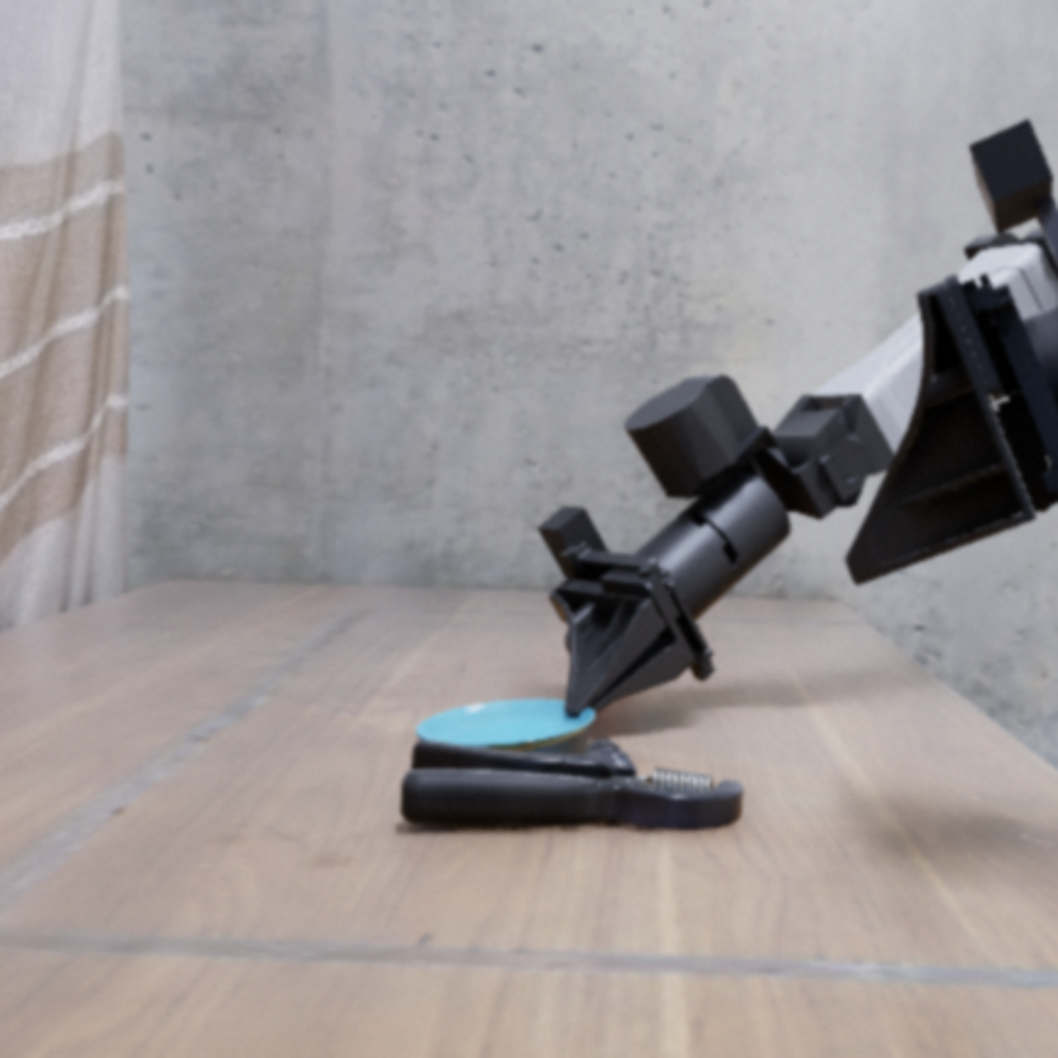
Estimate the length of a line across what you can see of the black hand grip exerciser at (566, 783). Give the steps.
Physical size ≈ 15.9 cm
Edges: (401, 782), (744, 786)
Size in pixels = √((744 − 401)² + (786 − 782)²) = 343 px
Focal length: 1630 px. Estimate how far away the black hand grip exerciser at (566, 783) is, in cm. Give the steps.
Depth = focal length × physical size / size in pixels = 1630 × 15.9 / 343 = 75.6 cm
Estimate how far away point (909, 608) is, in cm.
179.1
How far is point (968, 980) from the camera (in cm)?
52.9
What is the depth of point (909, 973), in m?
0.535
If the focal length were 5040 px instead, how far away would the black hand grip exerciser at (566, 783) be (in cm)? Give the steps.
Depth = focal length × physical size / size in pixels = 5040 × 15.9 / 343 = 233.6 cm
